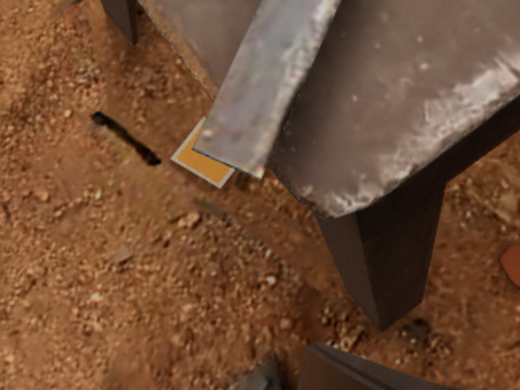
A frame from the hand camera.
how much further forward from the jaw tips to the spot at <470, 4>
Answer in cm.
14.9
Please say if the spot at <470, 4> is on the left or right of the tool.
right
